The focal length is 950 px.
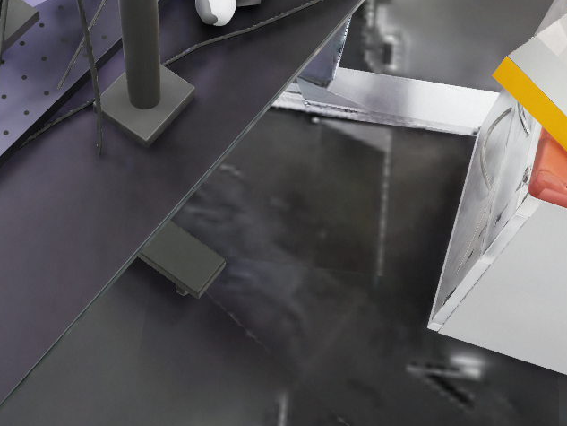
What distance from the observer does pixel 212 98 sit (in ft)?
2.82

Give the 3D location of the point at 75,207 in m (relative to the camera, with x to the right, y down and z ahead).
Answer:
(-0.174, -0.004, 0.804)

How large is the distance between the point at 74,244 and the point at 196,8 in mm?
248

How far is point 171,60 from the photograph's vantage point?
0.86 meters

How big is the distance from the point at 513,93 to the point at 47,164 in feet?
1.76

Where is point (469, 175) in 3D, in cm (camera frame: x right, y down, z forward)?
(31.7, -6.4, 161.2)

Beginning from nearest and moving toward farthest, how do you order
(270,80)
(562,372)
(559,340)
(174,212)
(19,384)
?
(19,384) < (174,212) < (270,80) < (559,340) < (562,372)

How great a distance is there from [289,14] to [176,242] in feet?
2.15

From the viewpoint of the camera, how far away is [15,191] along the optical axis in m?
0.81

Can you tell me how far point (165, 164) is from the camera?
828 millimetres

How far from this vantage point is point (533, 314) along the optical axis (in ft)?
4.46

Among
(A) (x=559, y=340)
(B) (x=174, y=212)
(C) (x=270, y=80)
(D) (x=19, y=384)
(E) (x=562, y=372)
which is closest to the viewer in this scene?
(D) (x=19, y=384)

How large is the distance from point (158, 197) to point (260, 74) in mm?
154

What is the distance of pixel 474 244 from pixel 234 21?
58.6 centimetres

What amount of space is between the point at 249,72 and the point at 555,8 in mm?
615

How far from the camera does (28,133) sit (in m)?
0.82

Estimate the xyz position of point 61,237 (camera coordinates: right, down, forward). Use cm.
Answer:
(-18.4, 2.0, 79.2)

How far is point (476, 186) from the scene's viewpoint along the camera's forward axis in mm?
1501

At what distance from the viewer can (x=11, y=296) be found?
2.517 feet

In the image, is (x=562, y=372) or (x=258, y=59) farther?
(x=562, y=372)

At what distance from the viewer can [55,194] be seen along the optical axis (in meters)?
0.81

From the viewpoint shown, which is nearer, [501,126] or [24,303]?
[24,303]

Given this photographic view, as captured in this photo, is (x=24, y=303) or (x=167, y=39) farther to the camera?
(x=167, y=39)
